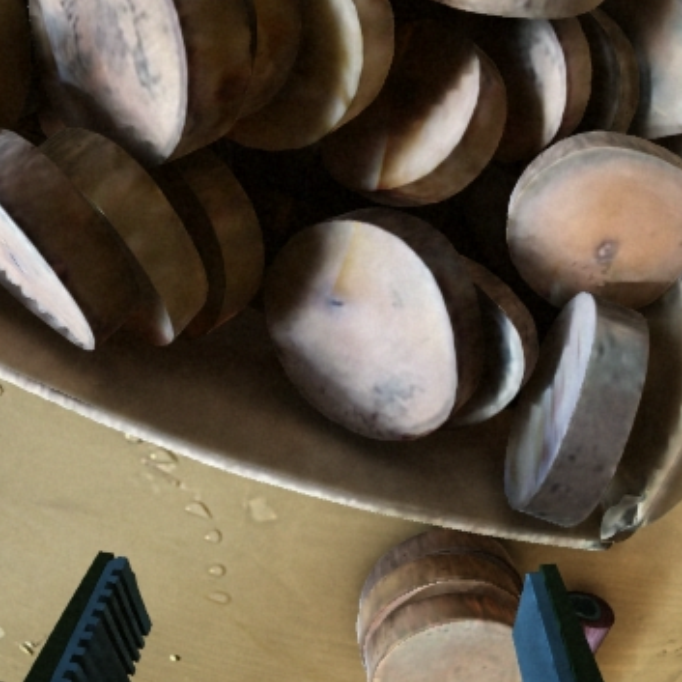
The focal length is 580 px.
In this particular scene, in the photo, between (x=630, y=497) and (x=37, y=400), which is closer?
(x=630, y=497)

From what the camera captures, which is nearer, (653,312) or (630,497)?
(630,497)

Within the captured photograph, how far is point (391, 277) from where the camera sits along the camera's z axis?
15.6 centimetres

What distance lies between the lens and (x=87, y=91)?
0.446 ft

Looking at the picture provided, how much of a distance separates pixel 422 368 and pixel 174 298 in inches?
2.76

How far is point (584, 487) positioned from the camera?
0.148 metres

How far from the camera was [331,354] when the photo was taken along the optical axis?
17.7 centimetres

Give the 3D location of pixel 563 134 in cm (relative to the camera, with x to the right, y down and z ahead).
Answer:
(7.1, -6.5, 16.7)

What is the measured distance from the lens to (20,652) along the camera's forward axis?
10.46 inches

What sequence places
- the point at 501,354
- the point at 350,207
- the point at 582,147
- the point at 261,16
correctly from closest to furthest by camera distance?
the point at 261,16 → the point at 582,147 → the point at 501,354 → the point at 350,207

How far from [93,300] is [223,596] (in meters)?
0.181

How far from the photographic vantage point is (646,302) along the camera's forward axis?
18.2cm

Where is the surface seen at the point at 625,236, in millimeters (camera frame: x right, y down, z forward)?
(89, -31, 165)

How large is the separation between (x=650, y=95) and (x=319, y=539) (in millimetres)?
226

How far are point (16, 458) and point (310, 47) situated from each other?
21.1cm

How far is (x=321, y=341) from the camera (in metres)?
0.177

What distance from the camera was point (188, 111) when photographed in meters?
0.119
